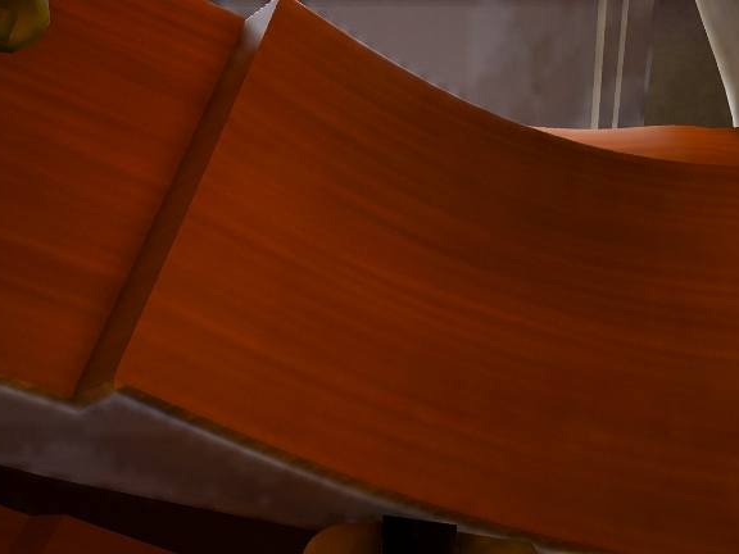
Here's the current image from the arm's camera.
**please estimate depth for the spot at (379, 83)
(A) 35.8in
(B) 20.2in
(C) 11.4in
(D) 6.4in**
D

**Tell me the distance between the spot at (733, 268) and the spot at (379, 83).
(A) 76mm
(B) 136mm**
A

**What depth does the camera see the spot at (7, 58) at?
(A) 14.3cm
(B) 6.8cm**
A

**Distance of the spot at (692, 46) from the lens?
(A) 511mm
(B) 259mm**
A

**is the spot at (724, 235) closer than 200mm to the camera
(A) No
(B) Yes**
B

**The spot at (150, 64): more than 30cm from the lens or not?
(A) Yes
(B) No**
B

